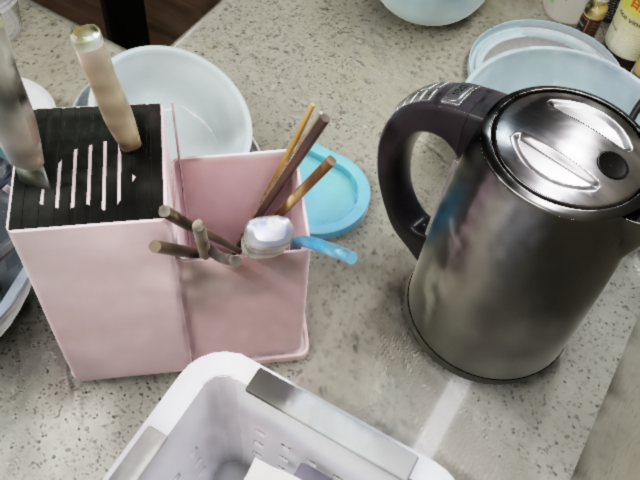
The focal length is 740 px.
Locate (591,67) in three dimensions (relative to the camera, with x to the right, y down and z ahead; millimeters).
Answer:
(290, -184, 789)

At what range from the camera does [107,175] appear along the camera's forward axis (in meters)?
0.479

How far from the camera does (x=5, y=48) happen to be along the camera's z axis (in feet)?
1.248

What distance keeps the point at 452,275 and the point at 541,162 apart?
0.122 metres

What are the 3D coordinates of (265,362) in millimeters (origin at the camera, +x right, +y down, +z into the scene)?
(-49, 109, 658)

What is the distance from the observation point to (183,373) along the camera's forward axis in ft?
1.673

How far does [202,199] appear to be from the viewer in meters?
0.614

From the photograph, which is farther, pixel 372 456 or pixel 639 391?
pixel 639 391

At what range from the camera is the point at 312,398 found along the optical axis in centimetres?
50.2

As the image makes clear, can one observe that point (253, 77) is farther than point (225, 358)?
Yes

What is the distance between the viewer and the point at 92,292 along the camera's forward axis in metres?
0.519

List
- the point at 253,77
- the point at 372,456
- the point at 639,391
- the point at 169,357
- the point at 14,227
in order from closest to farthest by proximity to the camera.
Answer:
the point at 14,227, the point at 372,456, the point at 639,391, the point at 169,357, the point at 253,77

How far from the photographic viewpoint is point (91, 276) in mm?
502

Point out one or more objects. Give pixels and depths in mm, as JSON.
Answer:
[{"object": "electric kettle", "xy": [514, 294], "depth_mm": 545}, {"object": "chopstick", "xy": [154, 246], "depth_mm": 455}, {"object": "blue straw", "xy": [326, 248], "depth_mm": 494}]

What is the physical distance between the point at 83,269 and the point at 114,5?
3.786 feet

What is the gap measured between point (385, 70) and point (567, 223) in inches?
18.09

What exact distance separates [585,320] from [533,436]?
13.6cm

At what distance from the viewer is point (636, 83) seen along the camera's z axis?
0.765 meters
